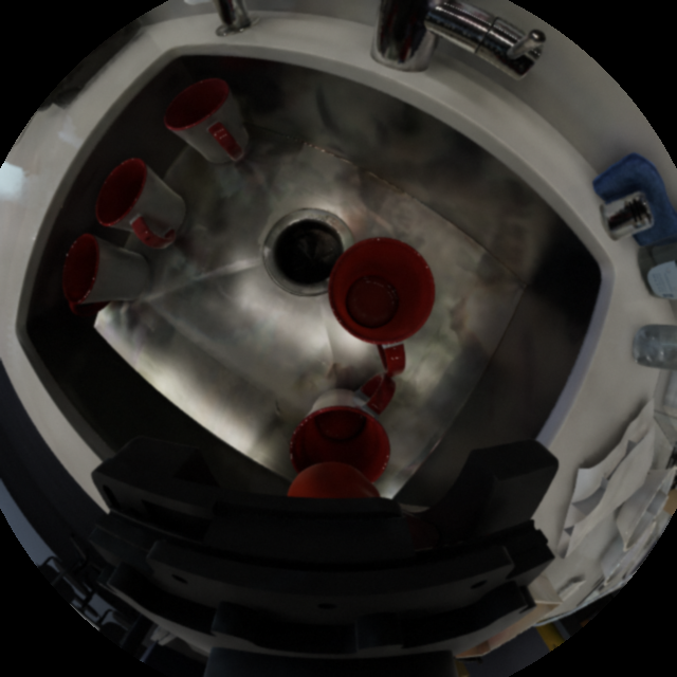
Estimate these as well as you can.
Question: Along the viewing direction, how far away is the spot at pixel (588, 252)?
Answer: About 162mm

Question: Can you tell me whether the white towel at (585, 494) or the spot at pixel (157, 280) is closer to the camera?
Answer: The white towel at (585, 494)

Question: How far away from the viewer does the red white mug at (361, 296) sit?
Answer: About 312mm

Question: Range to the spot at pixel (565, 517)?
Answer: About 159mm

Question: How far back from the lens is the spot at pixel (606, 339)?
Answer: About 145mm

